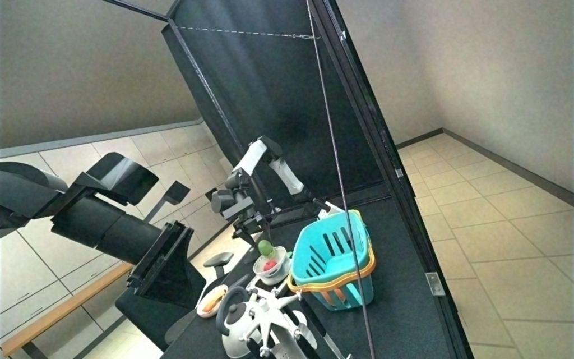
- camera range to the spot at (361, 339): 36.2 centimeters
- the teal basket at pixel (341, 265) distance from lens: 56.1 centimeters
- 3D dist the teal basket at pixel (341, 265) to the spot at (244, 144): 88.5 centimeters
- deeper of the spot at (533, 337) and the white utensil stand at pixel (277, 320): The spot at (533, 337)
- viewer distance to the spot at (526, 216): 125.0 centimeters
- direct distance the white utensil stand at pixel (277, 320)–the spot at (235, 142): 106.5 centimeters
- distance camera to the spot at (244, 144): 118.3 centimeters
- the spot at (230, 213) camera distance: 55.3 centimeters
